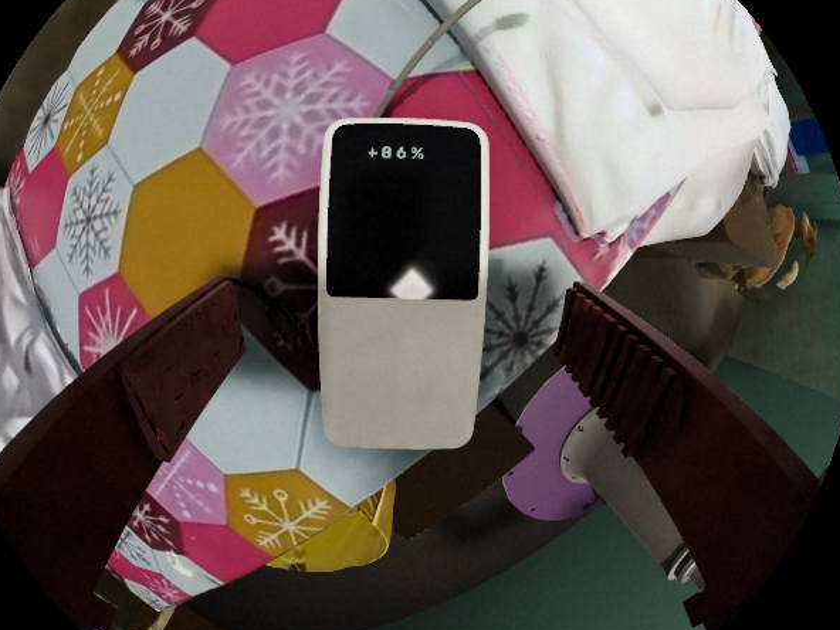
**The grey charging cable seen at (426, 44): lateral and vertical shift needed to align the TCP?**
You'd go 1.0 centimeters to the right and 9.0 centimeters up.

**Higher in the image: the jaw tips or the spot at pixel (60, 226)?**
In the image, the spot at pixel (60, 226) appears higher than the jaw tips.

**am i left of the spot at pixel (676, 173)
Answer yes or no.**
yes

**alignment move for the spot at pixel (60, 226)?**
About 27.2 centimeters to the left and 3.8 centimeters up.

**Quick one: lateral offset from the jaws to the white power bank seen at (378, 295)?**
Looks like 0.8 centimeters to the left.

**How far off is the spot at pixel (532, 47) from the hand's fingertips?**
14.3 centimeters.

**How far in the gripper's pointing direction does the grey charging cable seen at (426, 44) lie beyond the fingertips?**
5.3 centimeters more.

